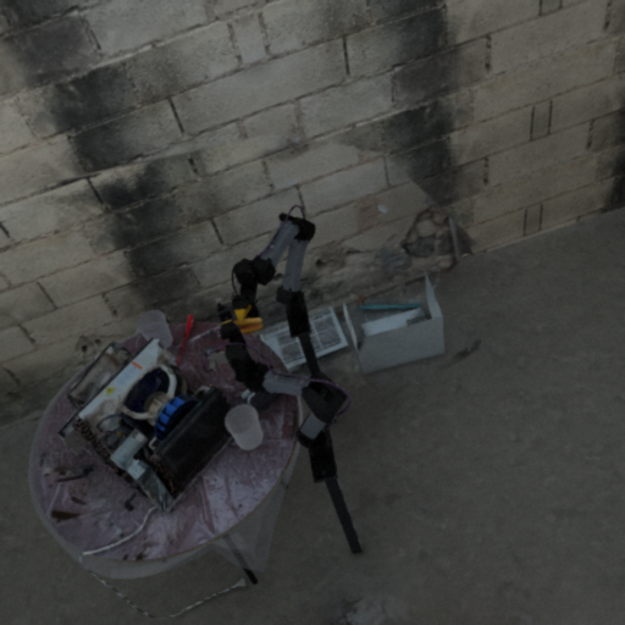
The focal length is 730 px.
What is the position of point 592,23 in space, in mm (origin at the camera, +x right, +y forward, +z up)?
(1155, 3031, 1191)

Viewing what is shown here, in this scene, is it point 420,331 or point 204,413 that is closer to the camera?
point 204,413

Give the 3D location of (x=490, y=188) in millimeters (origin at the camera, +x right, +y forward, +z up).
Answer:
(858, 3552, 599)

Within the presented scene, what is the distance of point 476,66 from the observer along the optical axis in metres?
3.029

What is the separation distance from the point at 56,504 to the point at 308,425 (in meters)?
0.940

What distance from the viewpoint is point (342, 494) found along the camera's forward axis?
2620 mm

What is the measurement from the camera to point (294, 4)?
8.631 feet

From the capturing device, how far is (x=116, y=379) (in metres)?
2.404

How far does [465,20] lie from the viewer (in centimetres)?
286.2

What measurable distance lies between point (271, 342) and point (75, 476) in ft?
4.587

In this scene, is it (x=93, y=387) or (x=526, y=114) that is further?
(x=526, y=114)

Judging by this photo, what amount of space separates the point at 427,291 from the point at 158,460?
173.5 centimetres

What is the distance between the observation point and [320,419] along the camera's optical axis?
2.117 meters

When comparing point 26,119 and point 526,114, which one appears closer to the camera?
point 26,119

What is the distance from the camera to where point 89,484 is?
8.280ft

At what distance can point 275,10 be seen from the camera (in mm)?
2627

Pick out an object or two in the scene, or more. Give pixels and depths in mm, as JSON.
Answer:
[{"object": "open rectangular box", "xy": [387, 353], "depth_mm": 3431}, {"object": "translucent plastic cup", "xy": [248, 426], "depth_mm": 2542}, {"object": "white cord", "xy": [243, 581], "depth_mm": 2985}]

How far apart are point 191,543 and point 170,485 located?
0.229 m
